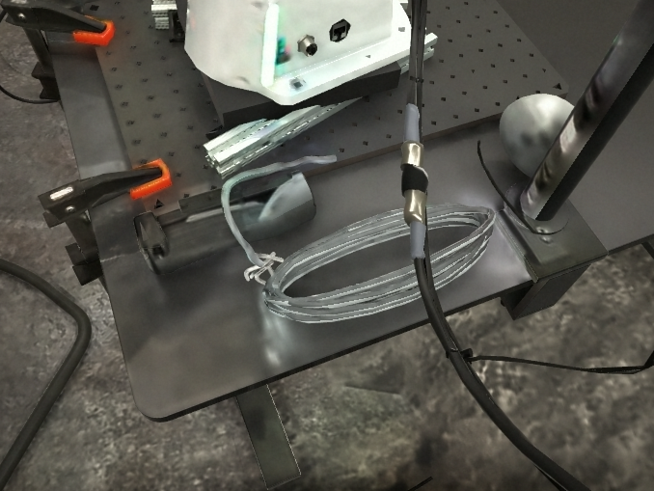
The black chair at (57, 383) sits 45.1 inches from the camera.
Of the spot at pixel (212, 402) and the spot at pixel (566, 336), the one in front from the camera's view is the spot at pixel (212, 402).
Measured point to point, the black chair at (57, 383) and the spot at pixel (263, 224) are 34.1 inches apart.
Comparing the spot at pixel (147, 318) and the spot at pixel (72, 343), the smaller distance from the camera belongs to the spot at pixel (147, 318).
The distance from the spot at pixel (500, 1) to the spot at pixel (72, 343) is 41.0 inches.
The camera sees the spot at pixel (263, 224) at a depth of 19.1 inches.
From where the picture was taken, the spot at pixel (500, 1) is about 27.6 inches away.
